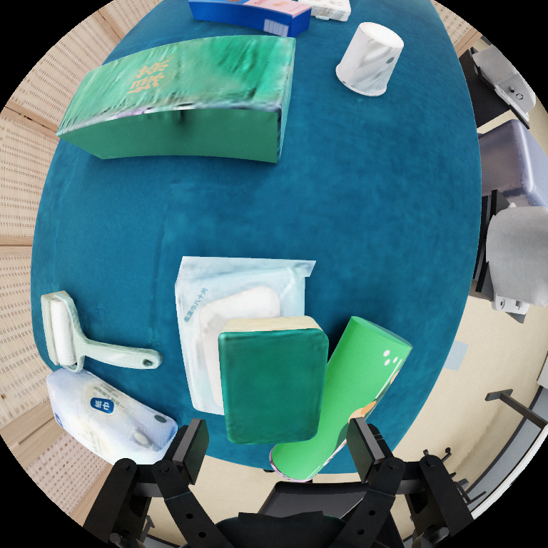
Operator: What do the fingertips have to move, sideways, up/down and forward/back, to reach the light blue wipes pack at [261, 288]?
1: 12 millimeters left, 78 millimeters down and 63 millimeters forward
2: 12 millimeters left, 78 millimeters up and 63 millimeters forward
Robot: 2
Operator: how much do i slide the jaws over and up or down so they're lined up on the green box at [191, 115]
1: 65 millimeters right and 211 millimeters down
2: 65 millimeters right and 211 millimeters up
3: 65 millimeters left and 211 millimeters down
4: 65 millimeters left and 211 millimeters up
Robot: 4
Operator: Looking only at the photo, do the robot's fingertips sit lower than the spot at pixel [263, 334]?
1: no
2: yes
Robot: 2
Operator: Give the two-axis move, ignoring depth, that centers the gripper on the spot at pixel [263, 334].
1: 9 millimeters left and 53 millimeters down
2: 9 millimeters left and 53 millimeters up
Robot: 2
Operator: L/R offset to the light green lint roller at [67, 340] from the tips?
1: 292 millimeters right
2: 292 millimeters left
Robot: 2
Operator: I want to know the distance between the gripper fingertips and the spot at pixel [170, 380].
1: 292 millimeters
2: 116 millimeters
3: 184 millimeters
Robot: 3
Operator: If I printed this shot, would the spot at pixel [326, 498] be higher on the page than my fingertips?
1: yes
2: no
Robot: 2
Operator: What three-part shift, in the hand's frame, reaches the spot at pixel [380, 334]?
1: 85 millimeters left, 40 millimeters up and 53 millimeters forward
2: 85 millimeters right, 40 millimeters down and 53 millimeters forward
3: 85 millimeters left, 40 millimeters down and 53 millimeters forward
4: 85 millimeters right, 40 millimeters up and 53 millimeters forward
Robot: 4
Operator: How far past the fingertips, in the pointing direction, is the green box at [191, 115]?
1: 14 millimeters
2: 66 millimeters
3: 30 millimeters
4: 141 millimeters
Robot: 3
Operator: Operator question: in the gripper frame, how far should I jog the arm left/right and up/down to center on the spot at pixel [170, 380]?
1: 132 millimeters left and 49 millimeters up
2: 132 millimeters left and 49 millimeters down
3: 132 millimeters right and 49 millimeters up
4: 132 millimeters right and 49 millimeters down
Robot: 2
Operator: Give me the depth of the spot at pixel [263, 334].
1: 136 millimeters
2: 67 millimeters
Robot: 1
